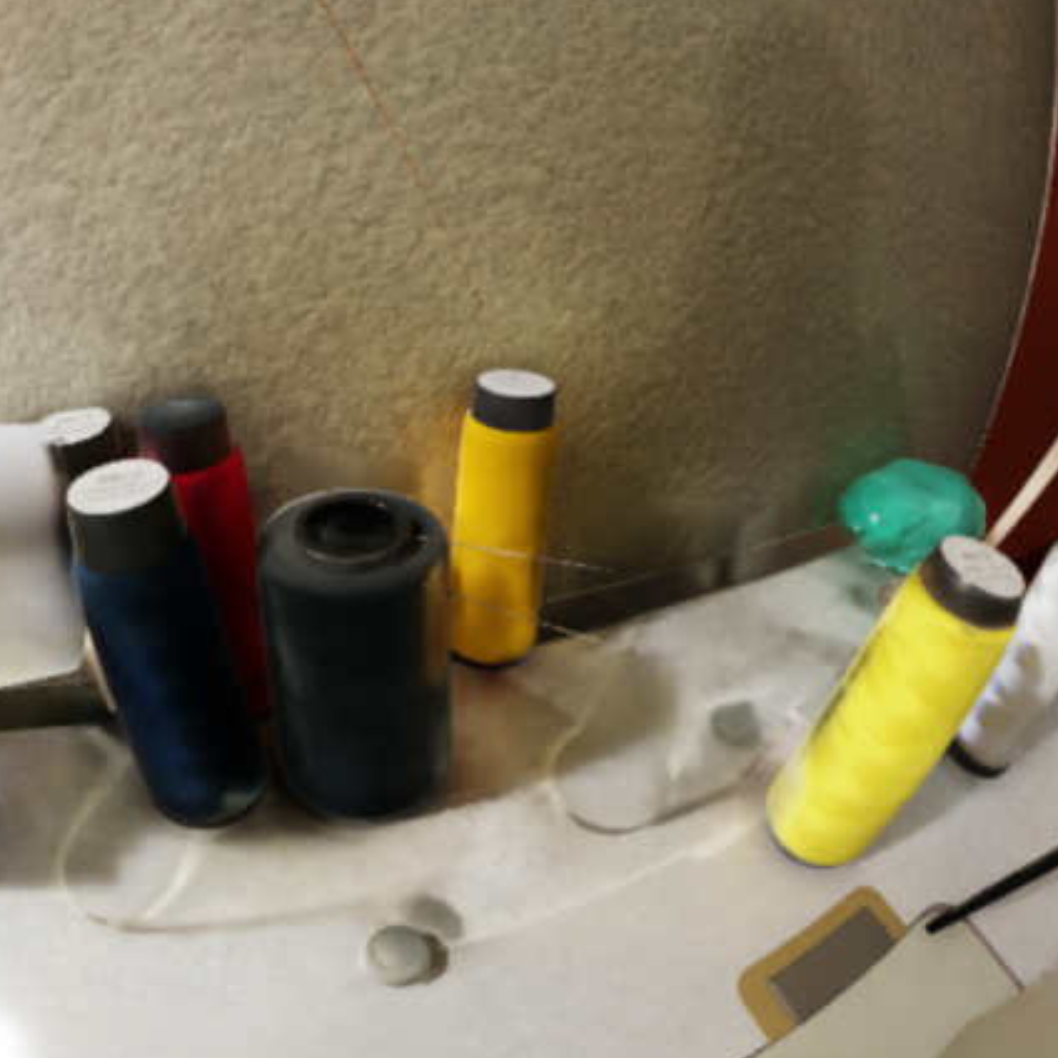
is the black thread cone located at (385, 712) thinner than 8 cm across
Yes.
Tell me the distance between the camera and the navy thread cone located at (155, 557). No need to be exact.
15 cm.
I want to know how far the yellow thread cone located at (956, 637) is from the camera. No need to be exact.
12 cm.
